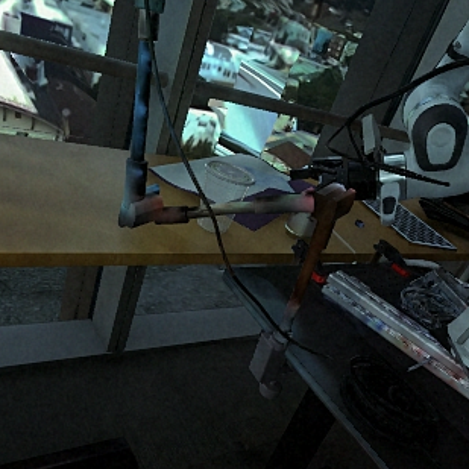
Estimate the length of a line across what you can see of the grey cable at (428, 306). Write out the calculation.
Physical span ≈ 10.2 cm
Edge pixels: (404, 288), (446, 320)
Apparent span = √((446 − 404)² + (320 − 288)²) = 53 px
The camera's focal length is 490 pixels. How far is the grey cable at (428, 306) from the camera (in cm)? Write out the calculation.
Depth = focal length × physical span / apparent span = 490 × 10.2 / 53 = 94.3 cm
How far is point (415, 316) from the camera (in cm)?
88.7
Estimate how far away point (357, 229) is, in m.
1.262
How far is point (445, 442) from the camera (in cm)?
65.7
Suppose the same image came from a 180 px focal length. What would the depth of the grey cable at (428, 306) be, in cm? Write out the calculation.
Depth = focal length × physical span / apparent span = 180 × 10.2 / 53 = 34.6 cm
